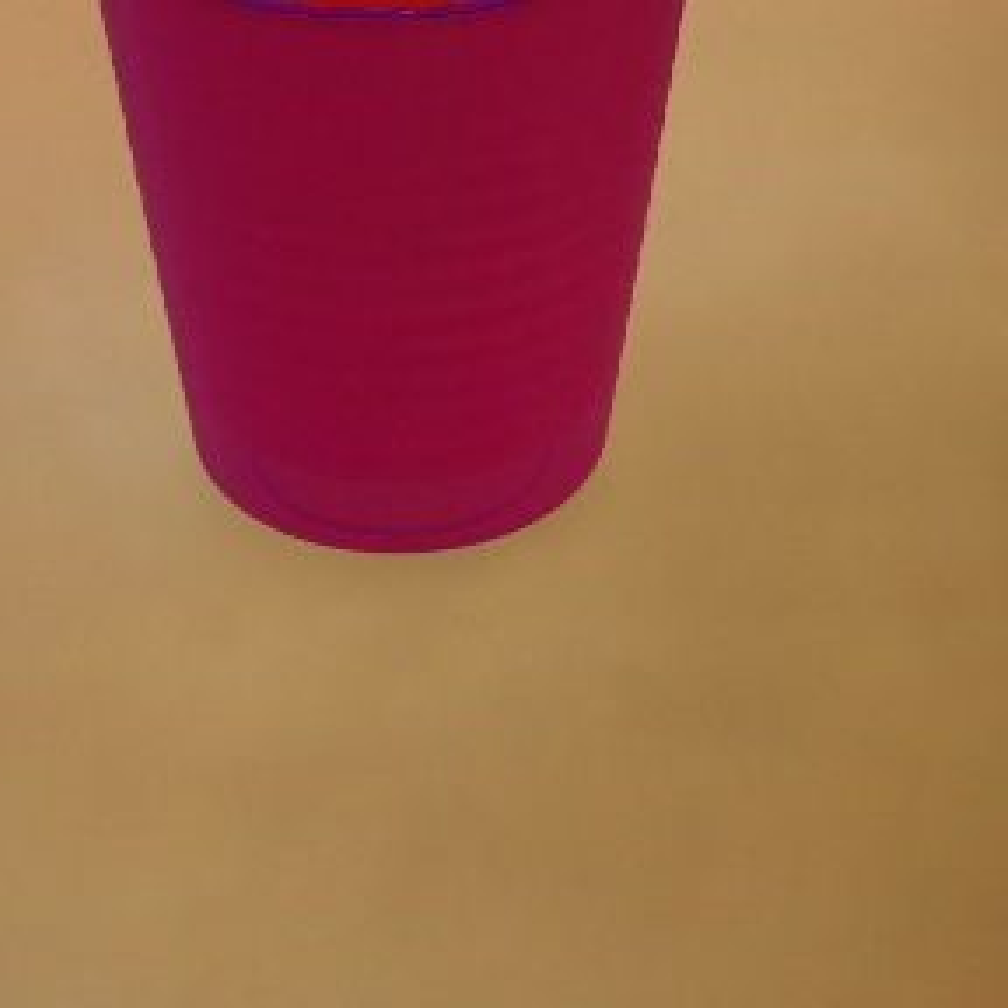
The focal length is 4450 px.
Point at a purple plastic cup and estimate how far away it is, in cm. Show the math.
Location: (432, 183)
Edges: (158, 276), (636, 276)
Size in pixels = 636 - 158 = 478 px
Physical size: about 5.8 cm
Depth = focal length * physical size / size in pixels = 4450 * 5.8 / 478 = 54.0 cm
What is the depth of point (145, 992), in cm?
48.4
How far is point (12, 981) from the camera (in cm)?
48.7
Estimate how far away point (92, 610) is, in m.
0.544
